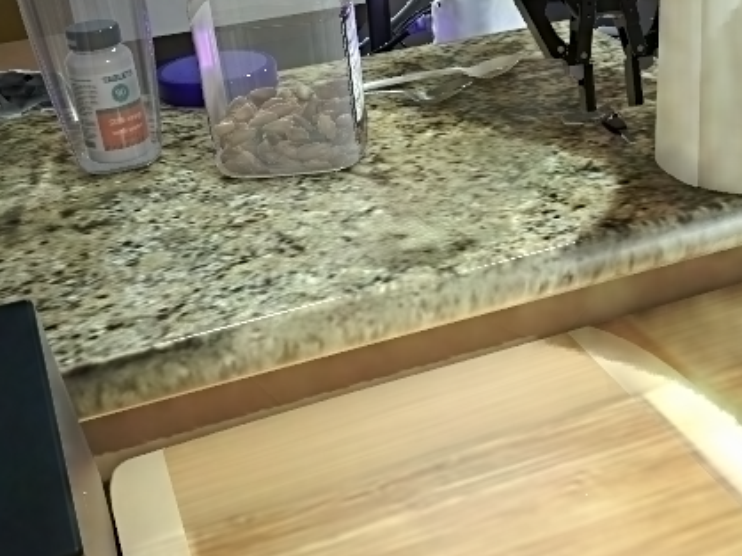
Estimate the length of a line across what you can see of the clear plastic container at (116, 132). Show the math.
Actual size ≈ 8.5 cm
Edges: (33, 50), (152, 37)
Size in pixels = sqrt((152 - 33)^2 + (50 - 37)^2) = 120 px
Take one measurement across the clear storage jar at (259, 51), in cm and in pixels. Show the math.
Actual size ≈ 11.6 cm
Edges: (197, 59), (356, 40)
Size in pixels = sqrt((356 - 197)^2 + (59 - 40)^2) = 160 px
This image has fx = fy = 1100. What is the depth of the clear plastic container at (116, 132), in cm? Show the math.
Distance from the camera = focal length * actual size / size in pixels = 1100 * 8.5 / 120 = 77.9 cm
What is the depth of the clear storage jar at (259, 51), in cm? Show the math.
Distance from the camera = focal length * actual size / size in pixels = 1100 * 11.6 / 160 = 79.8 cm
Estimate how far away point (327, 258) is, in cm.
70.6
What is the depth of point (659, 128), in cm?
79.4
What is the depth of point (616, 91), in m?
0.97
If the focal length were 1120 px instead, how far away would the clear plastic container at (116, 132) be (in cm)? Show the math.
Distance from the camera = focal length * actual size / size in pixels = 1120 * 8.5 / 120 = 79.3 cm
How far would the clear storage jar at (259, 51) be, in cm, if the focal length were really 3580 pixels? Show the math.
Distance from the camera = focal length * actual size / size in pixels = 3580 * 11.6 / 160 = 259.6 cm
